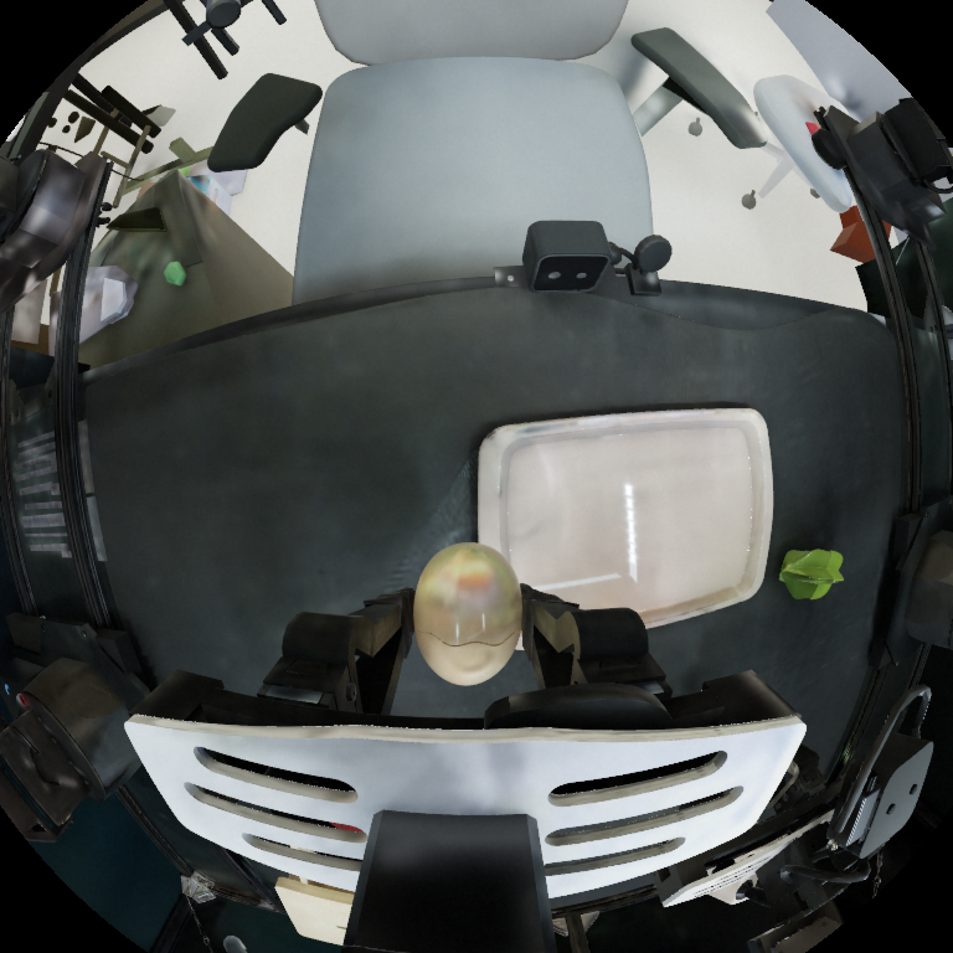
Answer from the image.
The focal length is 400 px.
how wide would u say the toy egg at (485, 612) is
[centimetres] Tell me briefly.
Somewhere near 3.9 cm.

